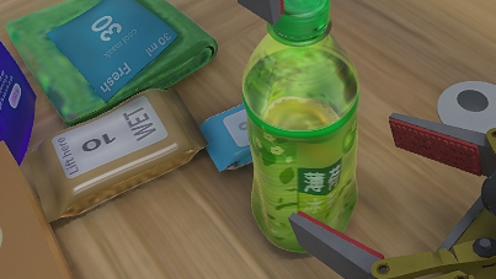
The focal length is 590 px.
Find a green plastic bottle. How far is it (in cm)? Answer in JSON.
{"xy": [318, 84], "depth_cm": 29.0}
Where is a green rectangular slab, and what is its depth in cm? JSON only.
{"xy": [76, 100], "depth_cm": 48.9}
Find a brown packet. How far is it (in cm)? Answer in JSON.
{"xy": [126, 161], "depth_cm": 43.2}
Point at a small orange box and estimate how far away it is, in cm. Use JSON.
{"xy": [16, 256], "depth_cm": 33.3}
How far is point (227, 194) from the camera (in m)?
0.439
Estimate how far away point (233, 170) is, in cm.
45.4
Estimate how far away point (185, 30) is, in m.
0.533
